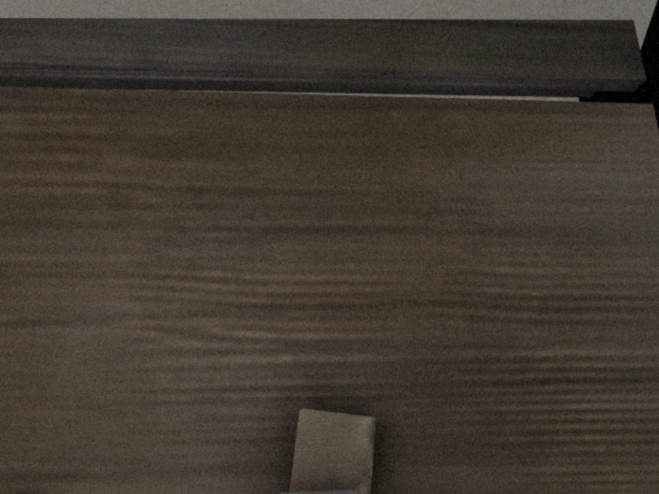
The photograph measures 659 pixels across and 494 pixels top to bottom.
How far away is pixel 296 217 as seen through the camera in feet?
0.897

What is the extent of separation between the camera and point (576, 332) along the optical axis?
0.872ft

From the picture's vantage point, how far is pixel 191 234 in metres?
0.269

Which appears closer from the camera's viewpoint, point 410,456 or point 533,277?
point 410,456

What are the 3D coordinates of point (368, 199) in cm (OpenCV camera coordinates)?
(1.8, -2.2, 27.7)

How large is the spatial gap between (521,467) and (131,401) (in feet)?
0.541

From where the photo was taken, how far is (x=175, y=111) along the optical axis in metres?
0.284

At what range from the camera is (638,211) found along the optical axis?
0.925 ft

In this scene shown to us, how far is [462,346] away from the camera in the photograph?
0.262m

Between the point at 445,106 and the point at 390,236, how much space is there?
0.236 ft

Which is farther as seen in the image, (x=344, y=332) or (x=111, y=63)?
(x=111, y=63)

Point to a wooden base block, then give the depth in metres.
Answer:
(344,442), 0.227 metres

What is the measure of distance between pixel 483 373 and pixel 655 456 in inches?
3.13

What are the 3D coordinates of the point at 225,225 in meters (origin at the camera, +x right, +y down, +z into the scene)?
(-0.047, -0.010, 0.271)

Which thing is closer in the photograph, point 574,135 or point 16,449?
point 16,449

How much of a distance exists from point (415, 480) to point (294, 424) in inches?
2.15

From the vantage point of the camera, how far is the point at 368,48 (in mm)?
298

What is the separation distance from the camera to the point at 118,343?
0.256m
